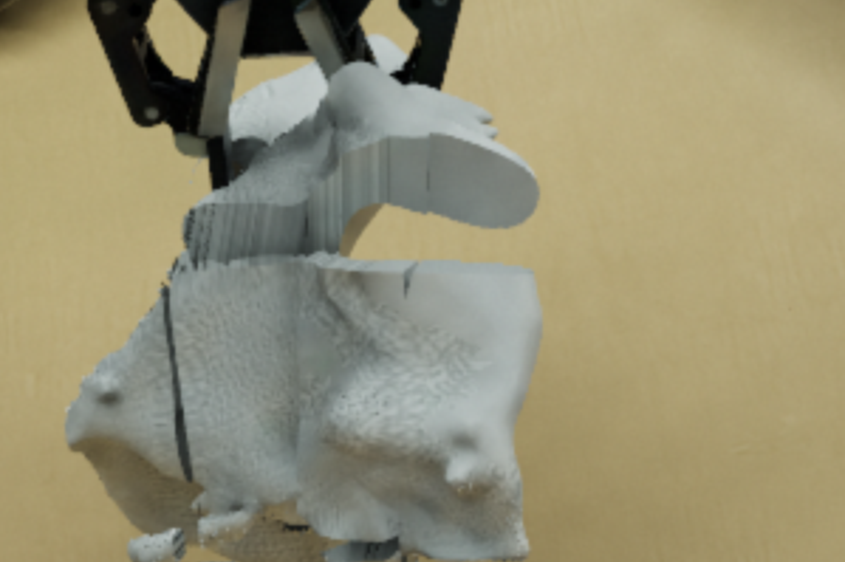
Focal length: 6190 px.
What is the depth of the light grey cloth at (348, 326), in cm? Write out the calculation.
Real size ≈ 14.7 cm
Opposite edges: (144, 313), (539, 339)
Size in pixels = √((539 − 144)² + (339 − 313)²) = 396 px
Depth = focal length × real size / size in pixels = 6190 × 14.7 / 396 = 229.8 cm
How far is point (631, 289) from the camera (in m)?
2.527
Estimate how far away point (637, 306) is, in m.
2.515
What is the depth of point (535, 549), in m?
2.372
